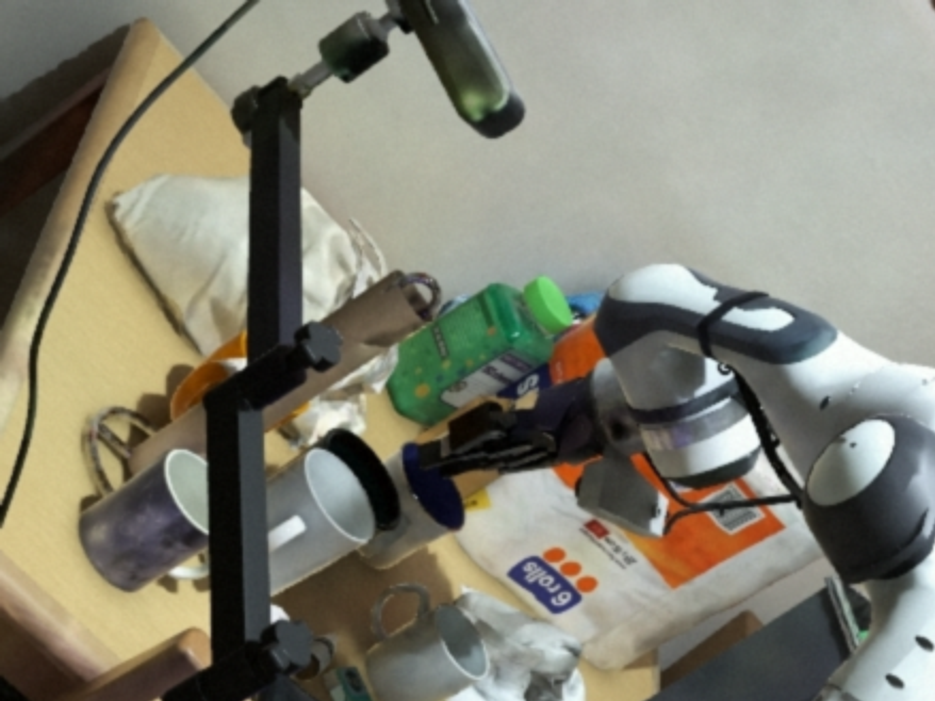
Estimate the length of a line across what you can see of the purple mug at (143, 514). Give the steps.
Physical size ~ 9.3 cm
Edge pixels: (143, 471), (143, 587)
Size in pixels = 587 - 471 = 116 px
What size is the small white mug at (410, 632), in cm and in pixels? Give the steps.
Physical size ~ 11.2 cm
Edge pixels: (387, 590), (447, 700)
Size in pixels = sqrt((447 - 387)**2 + (700 - 590)**2) = 125 px
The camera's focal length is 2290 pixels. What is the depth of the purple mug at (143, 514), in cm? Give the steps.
Depth = focal length * physical size / size in pixels = 2290 * 9.3 / 116 = 183.6 cm
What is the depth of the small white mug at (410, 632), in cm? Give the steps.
Depth = focal length * physical size / size in pixels = 2290 * 11.2 / 125 = 205.2 cm
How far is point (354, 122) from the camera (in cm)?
243.4
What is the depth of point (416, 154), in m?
2.46
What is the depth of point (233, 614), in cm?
101.2
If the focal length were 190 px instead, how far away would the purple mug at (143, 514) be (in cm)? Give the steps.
Depth = focal length * physical size / size in pixels = 190 * 9.3 / 116 = 15.2 cm
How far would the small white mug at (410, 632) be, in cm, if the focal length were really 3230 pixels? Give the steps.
Depth = focal length * physical size / size in pixels = 3230 * 11.2 / 125 = 289.4 cm
